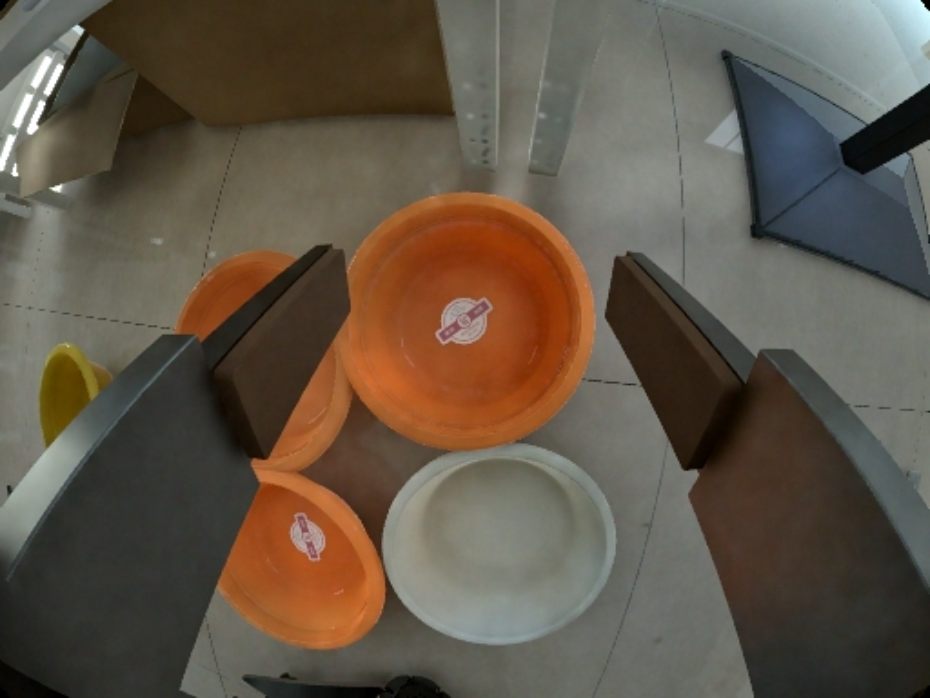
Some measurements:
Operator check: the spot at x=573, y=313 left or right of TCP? right
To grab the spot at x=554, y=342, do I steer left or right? right
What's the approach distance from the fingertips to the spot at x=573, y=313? approx. 33.4cm
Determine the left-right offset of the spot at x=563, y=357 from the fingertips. 10.5cm right
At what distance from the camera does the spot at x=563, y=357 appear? approx. 46.1cm
